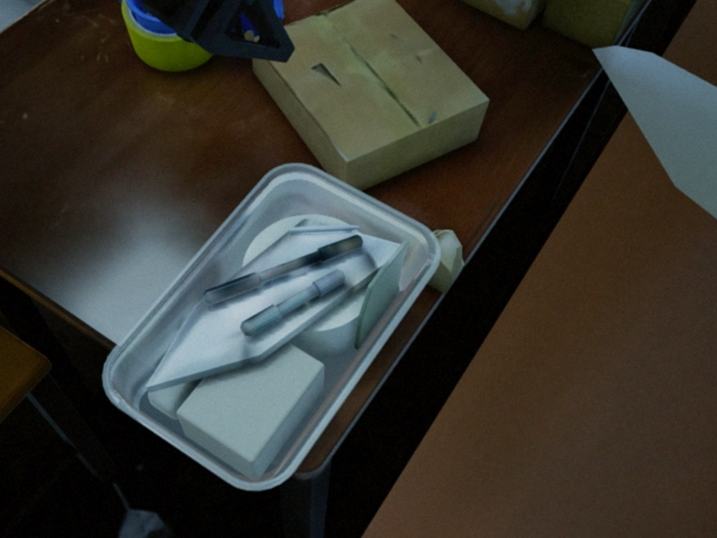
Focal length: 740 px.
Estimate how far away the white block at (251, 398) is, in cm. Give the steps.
Actual size: about 10.1 cm
Endpoints: (212, 453), (291, 344)
Size in pixels = sqrt((291 - 212)^2 + (453 - 344)^2) = 135 px
Distance from the camera = focal length * actual size / size in pixels = 740 * 10.1 / 135 = 55.4 cm
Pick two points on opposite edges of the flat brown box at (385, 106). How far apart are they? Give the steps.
Actual size: about 19.4 cm
Endpoints: (318, 13), (426, 162)
Size in pixels = sqrt((426 - 318)^2 + (162 - 13)^2) = 184 px
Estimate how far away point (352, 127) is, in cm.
68.2
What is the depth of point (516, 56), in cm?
81.4
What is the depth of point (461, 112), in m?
0.695
